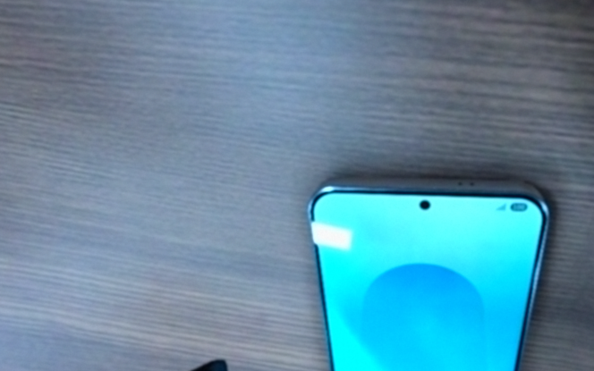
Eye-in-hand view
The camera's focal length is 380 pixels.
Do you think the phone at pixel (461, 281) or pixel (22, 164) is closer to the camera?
phone at pixel (461, 281)
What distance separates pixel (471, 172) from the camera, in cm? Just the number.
10.2
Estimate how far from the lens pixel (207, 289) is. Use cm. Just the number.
15.3
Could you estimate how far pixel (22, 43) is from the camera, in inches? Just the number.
5.0
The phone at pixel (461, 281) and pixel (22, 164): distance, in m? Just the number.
0.145
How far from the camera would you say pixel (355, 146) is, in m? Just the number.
0.110
